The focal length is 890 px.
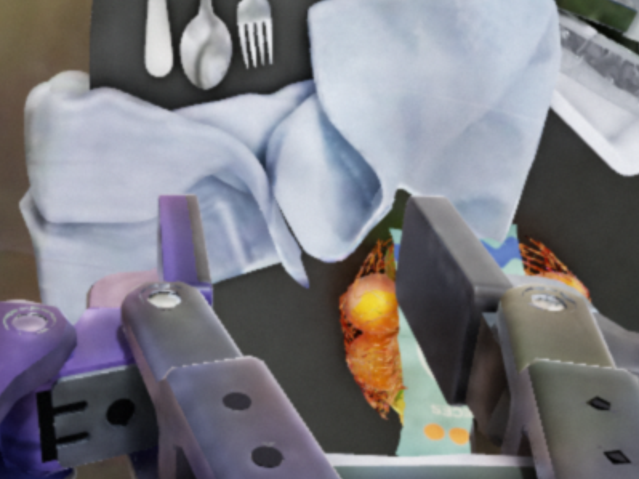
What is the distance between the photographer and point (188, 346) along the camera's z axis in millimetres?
111

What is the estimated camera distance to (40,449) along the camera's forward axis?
11.6cm

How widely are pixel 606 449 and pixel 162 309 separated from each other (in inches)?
2.14

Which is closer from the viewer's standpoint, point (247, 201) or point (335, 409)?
point (247, 201)

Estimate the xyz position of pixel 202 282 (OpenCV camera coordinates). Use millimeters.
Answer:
(-17, 6, 133)

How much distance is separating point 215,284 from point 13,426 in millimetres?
665

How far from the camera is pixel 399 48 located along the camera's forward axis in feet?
2.163

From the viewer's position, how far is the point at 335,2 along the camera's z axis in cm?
67.7

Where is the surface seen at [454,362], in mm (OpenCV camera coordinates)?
(20, 19, 147)

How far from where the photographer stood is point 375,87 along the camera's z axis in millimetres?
662

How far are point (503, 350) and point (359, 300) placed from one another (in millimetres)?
631

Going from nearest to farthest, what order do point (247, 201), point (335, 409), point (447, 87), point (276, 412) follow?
point (276, 412), point (447, 87), point (247, 201), point (335, 409)

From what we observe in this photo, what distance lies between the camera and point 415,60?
2.162 feet

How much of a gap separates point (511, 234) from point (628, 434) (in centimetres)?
67.5

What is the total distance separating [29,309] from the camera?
11.5cm

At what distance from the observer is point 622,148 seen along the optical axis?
76.3 cm
